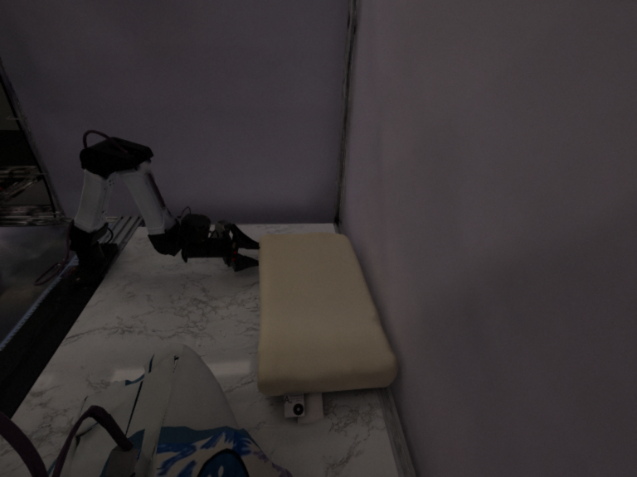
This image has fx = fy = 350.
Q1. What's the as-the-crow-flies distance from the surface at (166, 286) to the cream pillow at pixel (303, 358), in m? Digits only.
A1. 0.506

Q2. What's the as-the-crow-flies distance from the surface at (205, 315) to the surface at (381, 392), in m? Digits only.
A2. 0.471

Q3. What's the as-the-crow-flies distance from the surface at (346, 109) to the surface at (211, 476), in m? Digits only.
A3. 1.057

